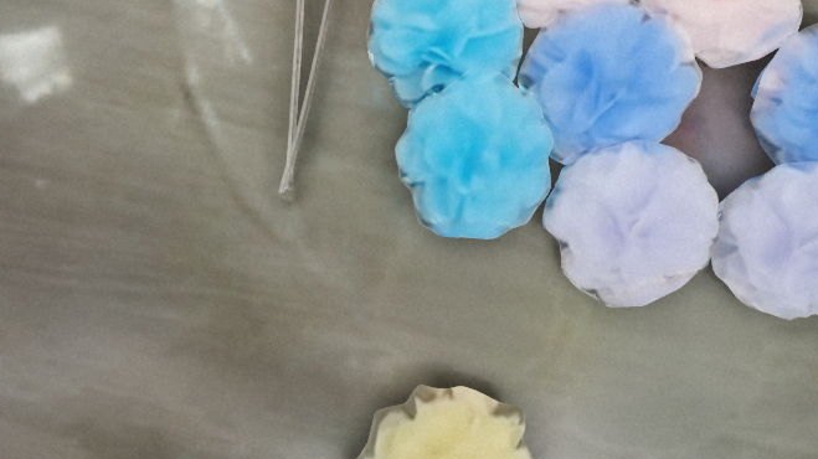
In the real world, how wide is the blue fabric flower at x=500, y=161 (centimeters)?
Approx. 4.7 cm.
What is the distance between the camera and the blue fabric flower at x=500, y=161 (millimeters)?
Approx. 153 mm.
